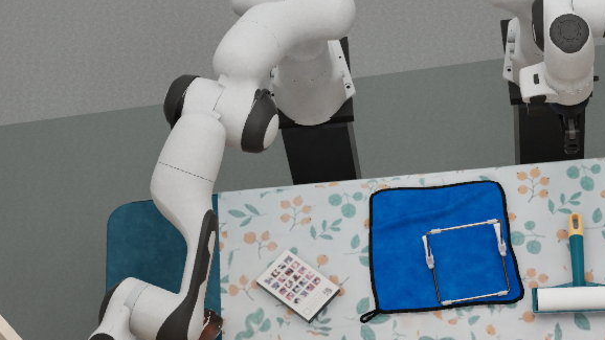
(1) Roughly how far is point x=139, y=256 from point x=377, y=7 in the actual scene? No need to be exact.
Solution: Approximately 140cm
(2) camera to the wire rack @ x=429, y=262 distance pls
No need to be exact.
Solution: Approximately 369cm
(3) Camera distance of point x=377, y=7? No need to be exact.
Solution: Approximately 495cm
